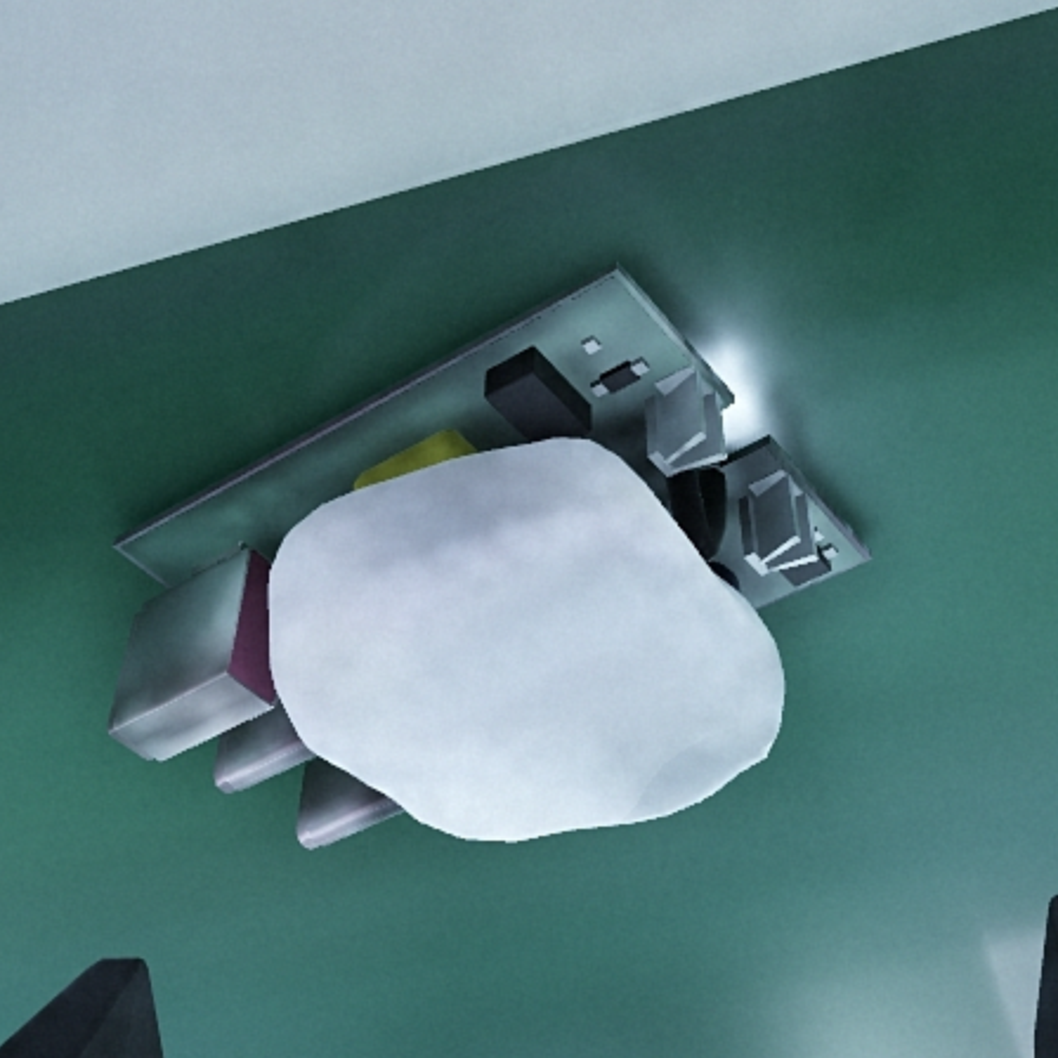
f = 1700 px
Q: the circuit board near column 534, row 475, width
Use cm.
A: I'd put it at 3.7 centimetres.
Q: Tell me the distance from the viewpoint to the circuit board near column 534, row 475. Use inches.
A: Close to 4.6 inches.
